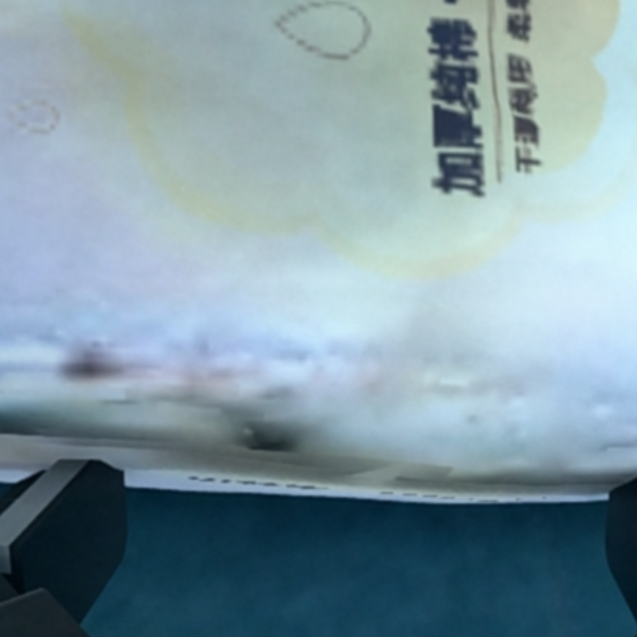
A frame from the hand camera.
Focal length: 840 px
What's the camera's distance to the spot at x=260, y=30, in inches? ~4.4in
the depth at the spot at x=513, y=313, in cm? ~11.1cm
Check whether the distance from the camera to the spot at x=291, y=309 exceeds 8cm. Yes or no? Yes
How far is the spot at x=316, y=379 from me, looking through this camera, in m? ~0.108m
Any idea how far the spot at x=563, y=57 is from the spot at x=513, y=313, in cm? ~3.8cm
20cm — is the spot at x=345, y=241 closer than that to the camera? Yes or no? Yes
